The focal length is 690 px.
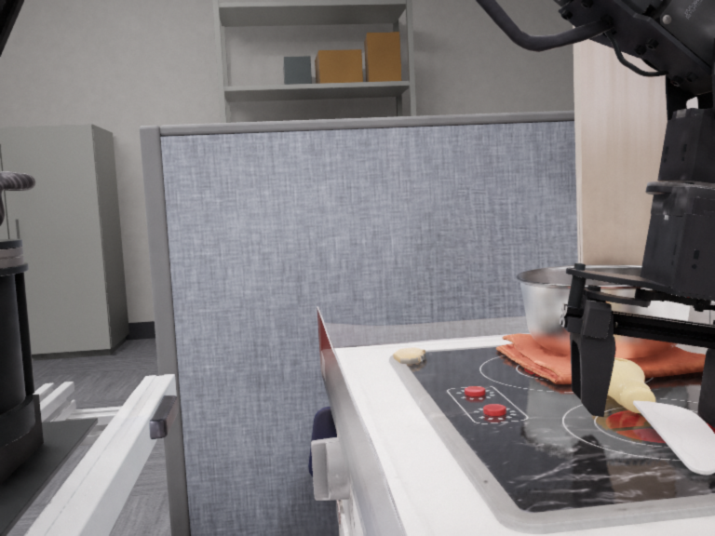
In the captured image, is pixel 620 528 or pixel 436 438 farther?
pixel 436 438

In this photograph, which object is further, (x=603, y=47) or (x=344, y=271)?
(x=344, y=271)

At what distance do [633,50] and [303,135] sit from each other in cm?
34.6

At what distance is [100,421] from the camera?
46.8 centimetres

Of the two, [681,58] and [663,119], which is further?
[663,119]

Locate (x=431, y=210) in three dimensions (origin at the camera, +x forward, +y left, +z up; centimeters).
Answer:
(64.3, -6.9, 5.3)

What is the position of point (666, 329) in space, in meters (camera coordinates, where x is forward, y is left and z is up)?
(0.327, -0.146, -0.029)

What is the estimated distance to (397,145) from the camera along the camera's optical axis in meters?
0.63

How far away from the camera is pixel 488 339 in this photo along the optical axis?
570mm

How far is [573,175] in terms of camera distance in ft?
2.15

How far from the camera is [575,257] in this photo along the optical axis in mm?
664

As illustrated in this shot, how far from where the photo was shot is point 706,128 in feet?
1.00

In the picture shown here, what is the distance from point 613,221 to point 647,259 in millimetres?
215

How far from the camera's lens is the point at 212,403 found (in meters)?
0.64

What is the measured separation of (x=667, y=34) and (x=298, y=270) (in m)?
0.40

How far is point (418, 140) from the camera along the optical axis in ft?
2.09

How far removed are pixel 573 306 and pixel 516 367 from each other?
0.14 m
